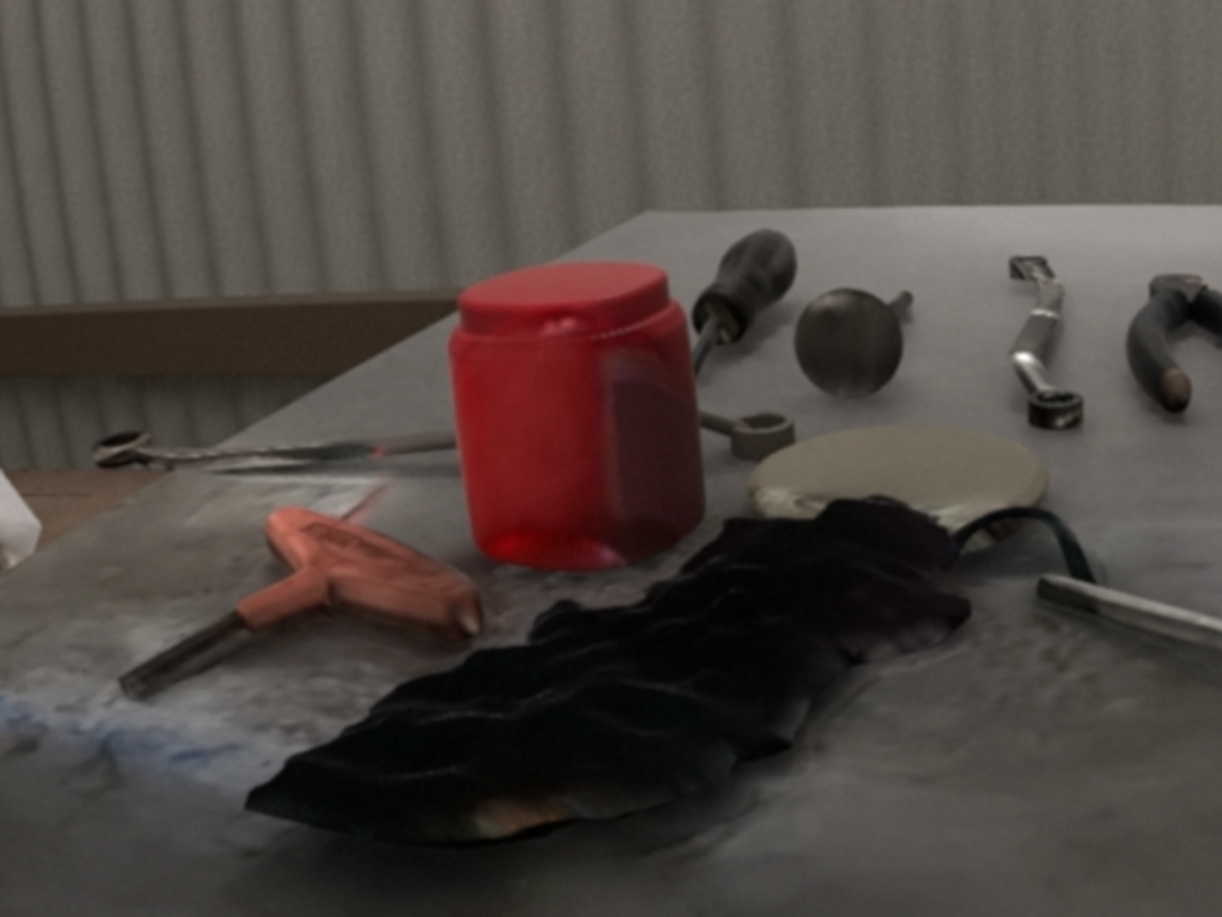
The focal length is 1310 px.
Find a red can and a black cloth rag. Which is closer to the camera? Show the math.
Red can: pixel (550, 370), depth ≈ 32.2 cm
Black cloth rag: pixel (471, 737), depth ≈ 22.9 cm
Depths: 22.9 < 32.2
Answer: black cloth rag
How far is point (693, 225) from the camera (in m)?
0.848
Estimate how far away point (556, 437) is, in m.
0.327
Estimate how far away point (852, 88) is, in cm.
117.7
